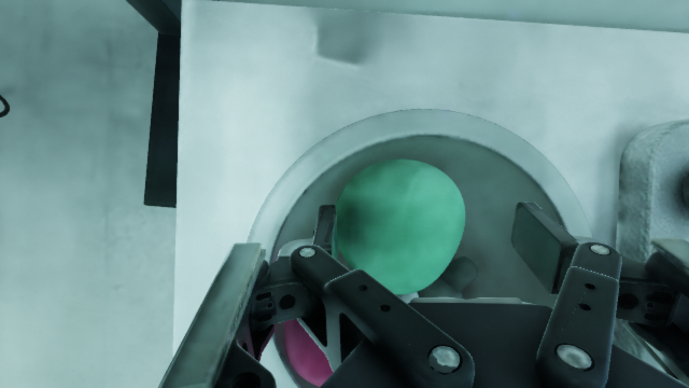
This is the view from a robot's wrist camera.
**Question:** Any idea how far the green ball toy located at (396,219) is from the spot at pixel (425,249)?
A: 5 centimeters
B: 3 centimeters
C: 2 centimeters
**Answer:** C

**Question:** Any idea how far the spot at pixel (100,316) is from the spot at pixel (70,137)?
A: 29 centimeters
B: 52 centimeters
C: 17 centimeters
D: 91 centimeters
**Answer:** A

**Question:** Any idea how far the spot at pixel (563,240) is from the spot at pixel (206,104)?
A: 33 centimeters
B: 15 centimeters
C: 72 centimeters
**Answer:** B

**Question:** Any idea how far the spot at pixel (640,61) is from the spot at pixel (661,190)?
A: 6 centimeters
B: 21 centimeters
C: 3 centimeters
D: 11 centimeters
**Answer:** A

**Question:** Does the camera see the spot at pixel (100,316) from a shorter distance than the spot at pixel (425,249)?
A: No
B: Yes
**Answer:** A

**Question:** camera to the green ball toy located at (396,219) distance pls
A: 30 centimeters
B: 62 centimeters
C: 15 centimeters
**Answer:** C

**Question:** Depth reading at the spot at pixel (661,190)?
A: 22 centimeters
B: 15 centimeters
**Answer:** B

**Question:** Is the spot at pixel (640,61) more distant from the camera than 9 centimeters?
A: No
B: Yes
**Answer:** B

